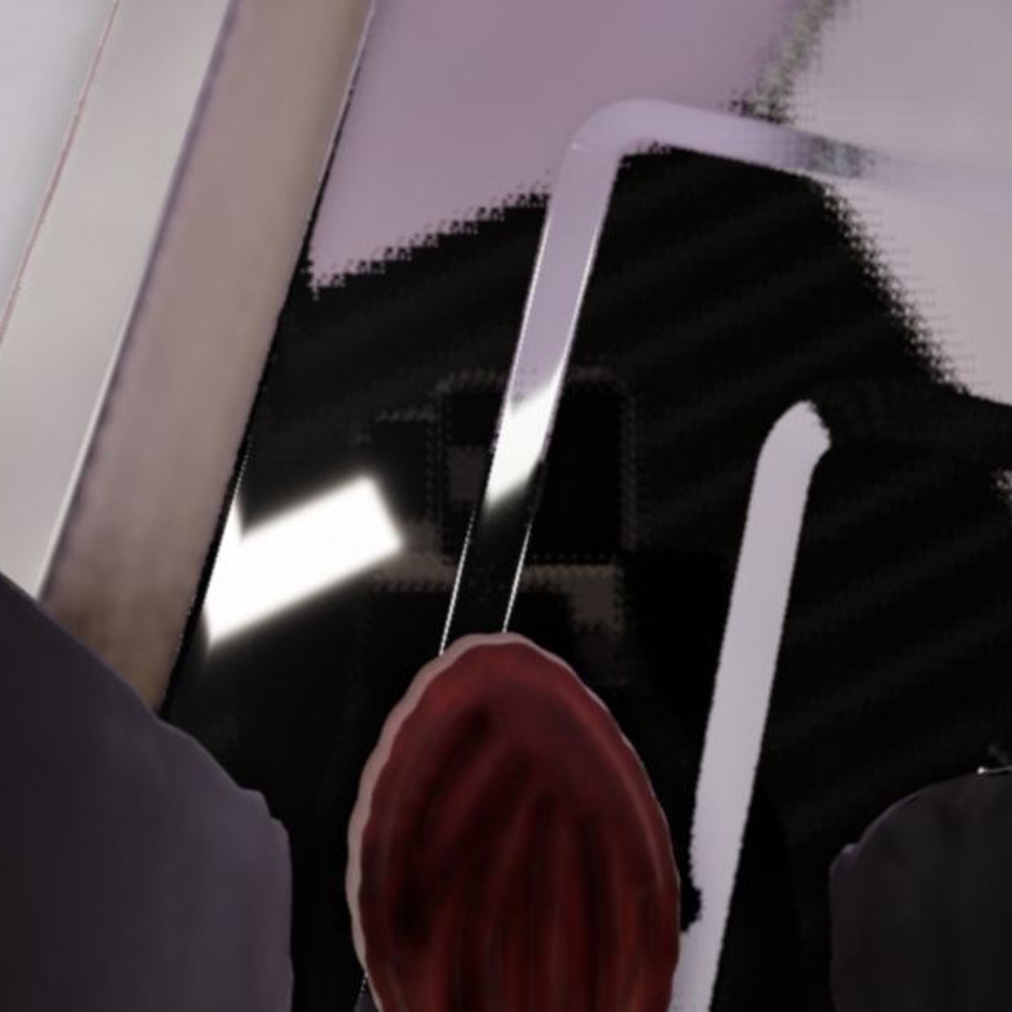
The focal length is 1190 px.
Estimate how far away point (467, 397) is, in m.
0.10
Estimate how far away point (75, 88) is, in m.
0.11
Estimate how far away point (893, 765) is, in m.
0.10
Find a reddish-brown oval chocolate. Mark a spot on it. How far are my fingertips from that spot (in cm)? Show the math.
Where the fingertips would meet: pixel (558, 808), depth ~ 7.9 cm
Reddish-brown oval chocolate: pixel (478, 890), depth ~ 7.9 cm
Ahead = object depth - fingertip depth = 7.9 - 7.9 = 0.0 cm
Right of the fingertips ~ -0.5 cm
Down from the fingertips ~ 0.5 cm
Distance = sqrt(ahead**2 + right**2 + down**2) = sqrt(0.0**2 + (-0.5)**2 + 0.5**2) = 0.7 cm
